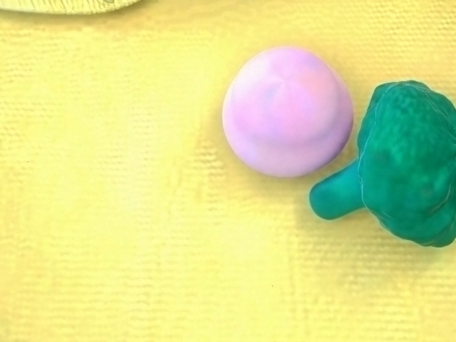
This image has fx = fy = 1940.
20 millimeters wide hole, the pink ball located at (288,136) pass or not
No.
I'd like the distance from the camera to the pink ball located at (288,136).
622 millimeters.
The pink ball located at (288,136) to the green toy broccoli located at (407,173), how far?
44 millimeters.
